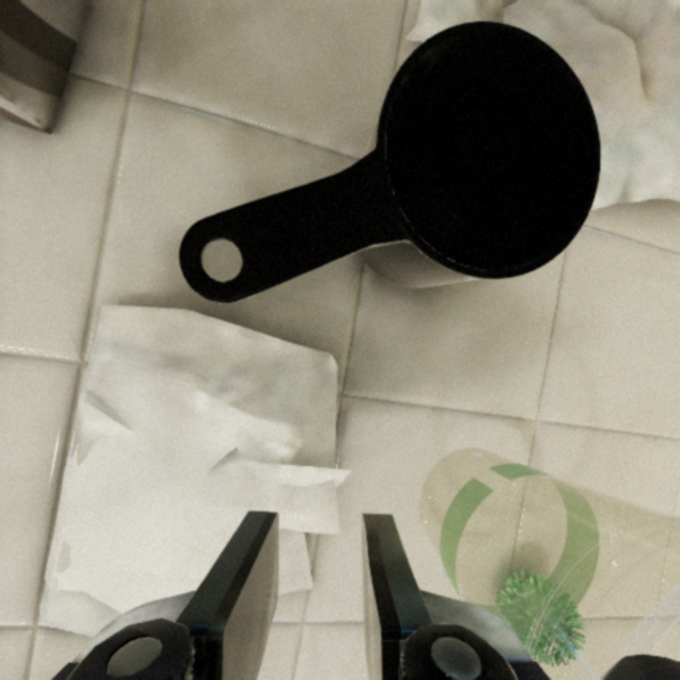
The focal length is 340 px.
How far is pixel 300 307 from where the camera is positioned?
0.154 metres

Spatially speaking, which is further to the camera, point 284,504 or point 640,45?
point 640,45

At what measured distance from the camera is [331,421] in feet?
0.425

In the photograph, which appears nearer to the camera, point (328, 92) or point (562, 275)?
point (328, 92)

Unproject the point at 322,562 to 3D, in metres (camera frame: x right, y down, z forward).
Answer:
(-0.009, 0.107, 0.161)

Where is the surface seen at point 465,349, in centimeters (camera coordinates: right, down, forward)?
(6.5, 0.5, 17.3)

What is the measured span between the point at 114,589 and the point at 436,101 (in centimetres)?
22.5

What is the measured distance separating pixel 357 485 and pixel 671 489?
20.1 cm

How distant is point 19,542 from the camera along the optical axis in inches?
5.28

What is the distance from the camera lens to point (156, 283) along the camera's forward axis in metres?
0.141

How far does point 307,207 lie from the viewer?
0.306 feet

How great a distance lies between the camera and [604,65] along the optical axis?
146 millimetres

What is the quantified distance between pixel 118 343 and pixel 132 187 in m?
0.065

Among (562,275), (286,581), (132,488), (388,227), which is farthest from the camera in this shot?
(562,275)

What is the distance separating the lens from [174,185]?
141 mm

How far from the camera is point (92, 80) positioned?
0.135 m

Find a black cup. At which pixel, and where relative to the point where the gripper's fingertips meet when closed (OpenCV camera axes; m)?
(476, 116), offset (0.060, -0.142, 0.058)
